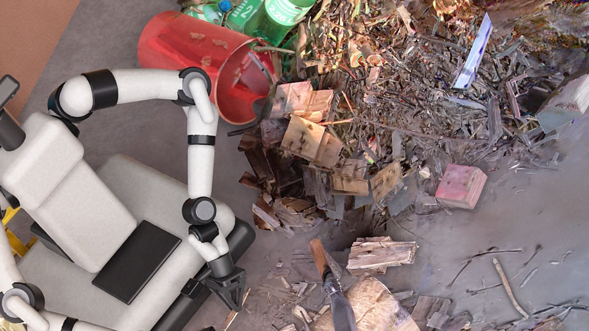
Operator: I'd like to know the distance between the curved blade near column 344, row 309 and the tan wood offcut near column 297, row 140.
Robot: About 0.51 meters
Operator: I'd like to know the distance between point column 225, row 256 and point column 237, row 65.
Robot: About 0.81 meters
Operator: I'd like to know the distance between point column 227, row 118 and point column 470, row 246.
Robot: About 0.86 meters
Operator: I'd like to know the distance between point column 19, row 159 and point column 214, row 88.
Robot: About 0.71 meters
